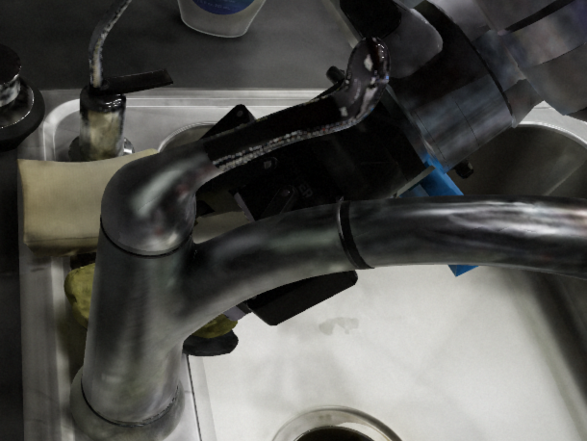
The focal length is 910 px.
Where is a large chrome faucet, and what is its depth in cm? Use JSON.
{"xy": [122, 380], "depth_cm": 46.7}
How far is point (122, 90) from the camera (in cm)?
60.8
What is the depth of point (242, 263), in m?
0.41
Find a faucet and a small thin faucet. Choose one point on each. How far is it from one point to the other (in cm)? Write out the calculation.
Faucet: pixel (164, 191), depth ≈ 38.0 cm
Small thin faucet: pixel (114, 12), depth ≈ 56.6 cm
Offset across the image ≈ 13.1 cm
Depth offset = 56.6 − 38.0 = 18.6 cm
Straight-line distance = √(offset across the image² + depth offset²) = √(13.1² + 18.6²) = 22.8 cm
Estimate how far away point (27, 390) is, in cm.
52.3
